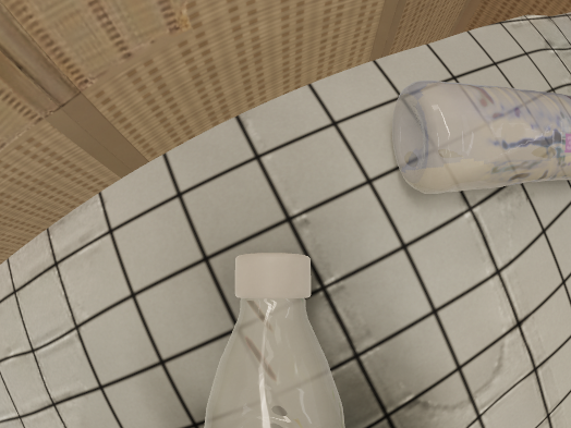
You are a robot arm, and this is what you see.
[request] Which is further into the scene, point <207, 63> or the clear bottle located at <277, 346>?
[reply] Point <207, 63>
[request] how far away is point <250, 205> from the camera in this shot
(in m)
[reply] Approximately 0.169 m
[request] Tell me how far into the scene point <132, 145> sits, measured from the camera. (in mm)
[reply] Approximately 455 mm
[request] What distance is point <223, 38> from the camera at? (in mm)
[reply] Approximately 371 mm
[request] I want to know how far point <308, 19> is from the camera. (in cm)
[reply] Approximately 41.1 cm
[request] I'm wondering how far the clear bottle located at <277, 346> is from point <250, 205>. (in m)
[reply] Approximately 0.083 m
